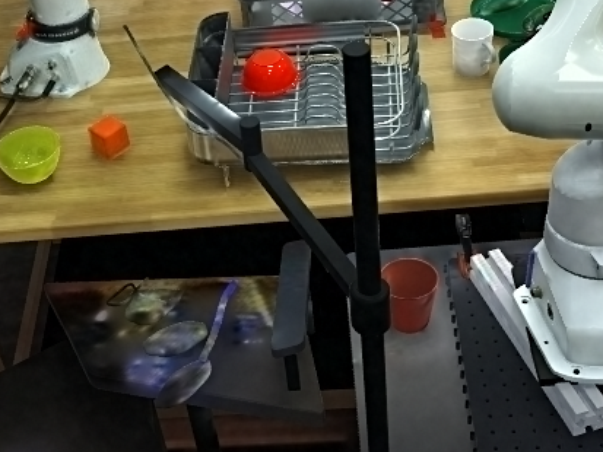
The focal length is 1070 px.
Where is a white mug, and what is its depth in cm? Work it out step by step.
Pixel: (469, 47)
Edges: (472, 19), (475, 77)
Span in pixels = sqrt((475 - 472)^2 + (77 - 19)^2) = 58 px
True span: about 10.7 cm
Distance from the camera = focal length * true span / span in pixels = 1070 * 10.7 / 58 = 197.4 cm
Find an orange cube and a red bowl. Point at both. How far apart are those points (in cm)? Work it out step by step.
Orange cube: at (111, 146), depth: about 194.0 cm
Red bowl: at (270, 70), depth: about 191.7 cm
Offset across the image: about 31.5 cm
Depth offset = 194.0 - 191.7 = 2.3 cm
Straight-line distance = sqrt(offset across the image^2 + depth offset^2) = sqrt(31.5^2 + 2.3^2) = 31.6 cm
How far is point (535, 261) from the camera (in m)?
1.410
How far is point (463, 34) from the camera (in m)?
1.975
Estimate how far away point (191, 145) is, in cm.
180.5
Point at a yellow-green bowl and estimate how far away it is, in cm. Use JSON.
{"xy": [38, 145], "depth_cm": 198.4}
